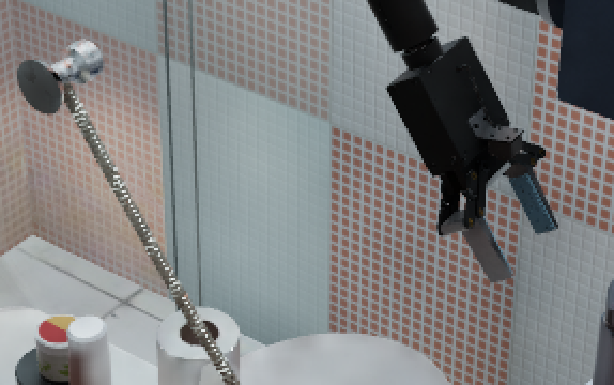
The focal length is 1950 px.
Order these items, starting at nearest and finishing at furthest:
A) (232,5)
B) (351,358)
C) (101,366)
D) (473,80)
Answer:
1. (473,80)
2. (101,366)
3. (351,358)
4. (232,5)

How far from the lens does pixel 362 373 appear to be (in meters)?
2.76

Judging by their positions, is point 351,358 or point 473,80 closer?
point 473,80

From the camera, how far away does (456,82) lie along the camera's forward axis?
1.75 meters

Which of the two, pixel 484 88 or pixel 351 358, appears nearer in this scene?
pixel 484 88

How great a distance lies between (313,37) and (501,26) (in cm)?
37.3

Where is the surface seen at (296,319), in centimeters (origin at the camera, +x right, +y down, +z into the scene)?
(-1.9, 22.7, 347.9)

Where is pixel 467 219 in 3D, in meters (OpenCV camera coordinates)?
(0.142, 0.024, 1.723)

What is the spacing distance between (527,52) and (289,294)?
0.79m

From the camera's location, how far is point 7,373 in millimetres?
2279

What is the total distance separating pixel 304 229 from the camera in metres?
3.35

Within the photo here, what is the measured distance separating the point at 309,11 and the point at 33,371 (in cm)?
114.6

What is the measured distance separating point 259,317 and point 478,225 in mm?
1820

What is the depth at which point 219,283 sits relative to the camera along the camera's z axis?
356.4 centimetres

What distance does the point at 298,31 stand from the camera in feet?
10.30

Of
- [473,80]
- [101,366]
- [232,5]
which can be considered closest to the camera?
[473,80]

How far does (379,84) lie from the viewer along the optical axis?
121.48 inches

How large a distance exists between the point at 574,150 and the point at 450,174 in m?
1.18

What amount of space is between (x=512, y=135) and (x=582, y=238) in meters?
1.26

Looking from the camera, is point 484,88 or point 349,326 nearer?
point 484,88

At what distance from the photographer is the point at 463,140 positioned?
174.1 centimetres

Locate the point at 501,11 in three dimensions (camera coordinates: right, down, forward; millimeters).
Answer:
(287, -267, 2866)

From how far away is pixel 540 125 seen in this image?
9.586 ft
